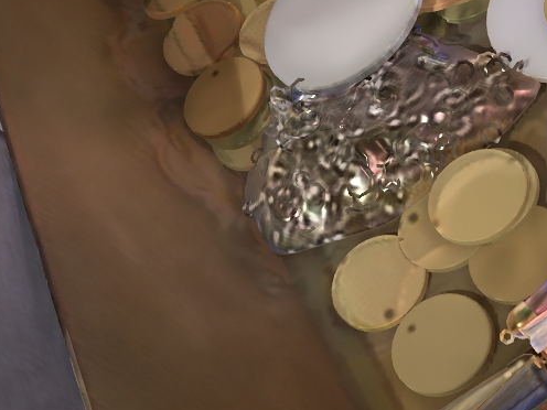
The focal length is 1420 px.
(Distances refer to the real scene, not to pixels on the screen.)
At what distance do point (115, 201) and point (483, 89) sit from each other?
3.92 inches

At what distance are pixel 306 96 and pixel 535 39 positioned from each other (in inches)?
2.49

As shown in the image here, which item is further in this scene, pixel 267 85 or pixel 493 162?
pixel 267 85

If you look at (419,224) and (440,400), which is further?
(419,224)

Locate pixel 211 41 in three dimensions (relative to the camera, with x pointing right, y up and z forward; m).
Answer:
(-0.019, 0.049, 0.428)

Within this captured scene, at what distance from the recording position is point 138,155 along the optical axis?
383 mm

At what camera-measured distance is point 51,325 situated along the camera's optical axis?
33.3 cm

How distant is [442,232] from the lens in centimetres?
35.7

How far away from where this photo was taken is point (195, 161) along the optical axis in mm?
400

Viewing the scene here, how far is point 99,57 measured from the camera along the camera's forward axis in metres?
0.408

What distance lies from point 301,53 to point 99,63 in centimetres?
5.8

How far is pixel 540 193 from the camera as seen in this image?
35.7cm

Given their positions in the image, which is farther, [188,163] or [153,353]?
[188,163]

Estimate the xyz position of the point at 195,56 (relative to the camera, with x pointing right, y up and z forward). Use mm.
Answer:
(-23, 45, 428)

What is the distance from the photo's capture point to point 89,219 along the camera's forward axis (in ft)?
1.140

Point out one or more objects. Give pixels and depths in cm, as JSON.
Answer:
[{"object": "silvery metal findings", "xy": [416, 104], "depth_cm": 37.3}, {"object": "round tan disc", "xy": [461, 344], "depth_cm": 34.3}]

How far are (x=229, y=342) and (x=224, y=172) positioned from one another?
0.076 metres

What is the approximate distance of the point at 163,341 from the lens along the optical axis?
0.328 m
